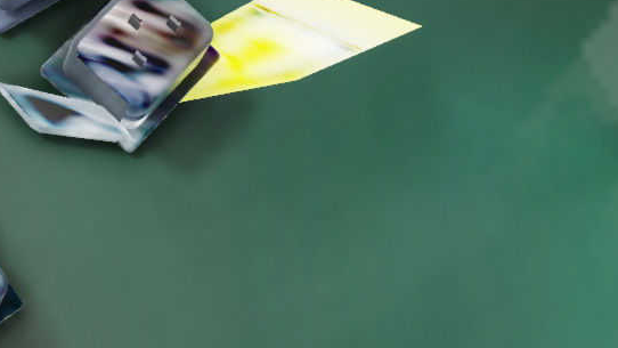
**Question:** Tell me how far into the scene the small glossy block seen at 140,26 sits, measured from the camera. Answer in centimeters. Answer in a sentence.
**Answer:** Relative to the camera, the small glossy block seen at 140,26 sits at a depth of 64.2 centimetres.

**Question:** what's the real distance the small glossy block seen at 140,26 to the spot at 131,181
Answer in centimeters. Answer in a sentence.
**Answer:** The vector from the small glossy block seen at 140,26 to the spot at 131,181 has a length of 5.4 centimetres.

**Question:** If I'm looking through this camera, how far away is the spot at 308,130? Answer in centimeters. Answer in a sentence.
**Answer:** Along the camera's viewing axis, the spot at 308,130 is 68.3 centimetres out.

**Question:** Tell me the distance between the spot at 169,225 and the spot at 415,204. Answer in centimeters. Answer in a sentence.
**Answer:** The segment joining the spot at 169,225 and the spot at 415,204 has a length of 8.4 centimetres.

**Question:** Estimate the camera's range to the spot at 415,204. Answer in centimeters. Tell me briefly.
**Answer:** The spot at 415,204 is at a depth of 68.6 centimetres.

**Question:** What's the 3D distance the spot at 308,130 to the spot at 487,312? Answer in centimeters. Answer in a sentence.
**Answer:** The Euclidean distance from the spot at 308,130 to the spot at 487,312 measures 8.5 centimetres.

